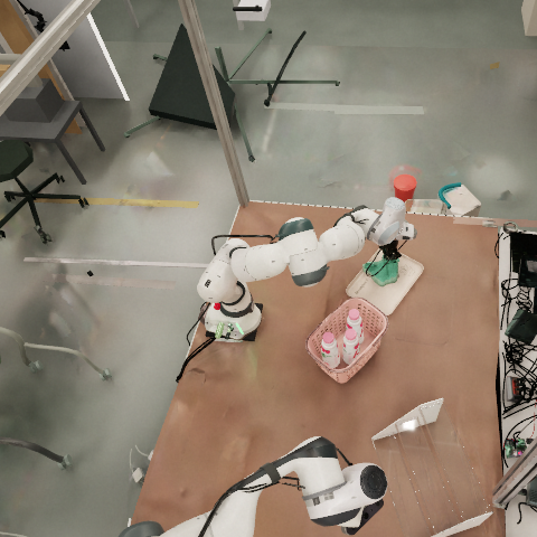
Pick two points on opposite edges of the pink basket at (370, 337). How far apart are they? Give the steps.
True size ≈ 30.6 cm
Opposite edges: (319, 366), (378, 308)
Size in the image = √((378 − 319)² + (366 − 308)²) = 83 px
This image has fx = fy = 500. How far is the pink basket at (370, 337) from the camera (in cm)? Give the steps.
Distance from the camera = focal length × true size / size in the image = 500 × 30.6 / 83 = 184.3 cm
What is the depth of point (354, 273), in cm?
214.4
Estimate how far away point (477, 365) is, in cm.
187.0
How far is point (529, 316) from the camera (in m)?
1.95
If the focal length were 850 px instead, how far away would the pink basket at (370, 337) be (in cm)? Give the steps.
Distance from the camera = focal length × true size / size in the image = 850 × 30.6 / 83 = 313.4 cm
